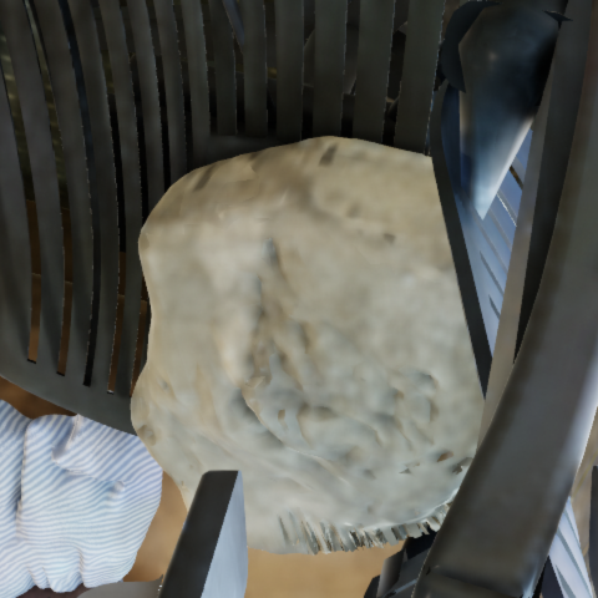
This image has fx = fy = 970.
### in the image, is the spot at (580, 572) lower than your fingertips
Yes.

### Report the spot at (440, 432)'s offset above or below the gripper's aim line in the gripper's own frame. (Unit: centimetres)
down by 18.3

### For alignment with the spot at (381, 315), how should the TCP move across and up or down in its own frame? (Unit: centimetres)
left by 1.3; down by 10.3

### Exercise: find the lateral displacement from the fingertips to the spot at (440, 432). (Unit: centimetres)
right by 2.1

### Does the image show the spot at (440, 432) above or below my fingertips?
Above.

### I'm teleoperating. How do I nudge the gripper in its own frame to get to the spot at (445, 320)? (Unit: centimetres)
right by 2.2; down by 10.5; forward by 35.5

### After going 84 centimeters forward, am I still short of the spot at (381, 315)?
No.

